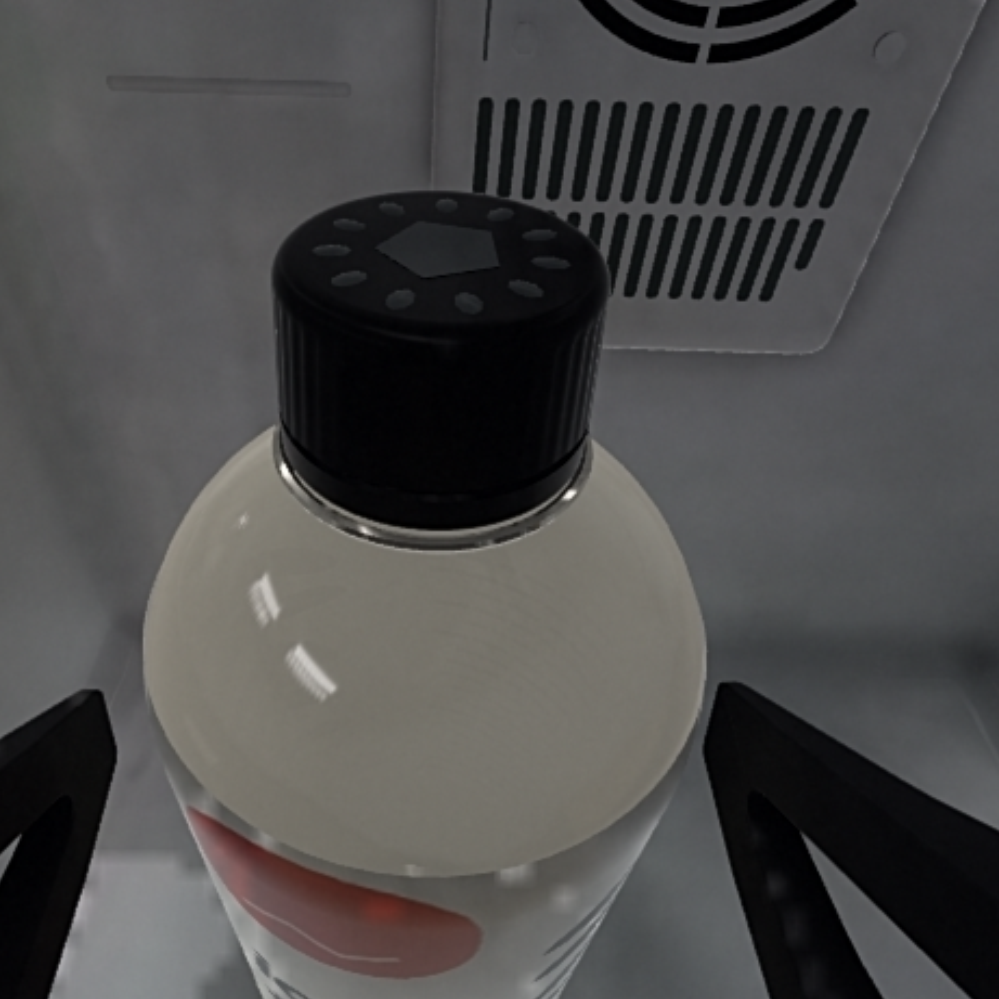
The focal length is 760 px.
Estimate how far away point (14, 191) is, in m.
0.19
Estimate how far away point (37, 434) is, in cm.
23.4
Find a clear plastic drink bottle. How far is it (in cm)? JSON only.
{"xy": [414, 928], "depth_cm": 7.9}
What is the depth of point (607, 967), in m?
0.23
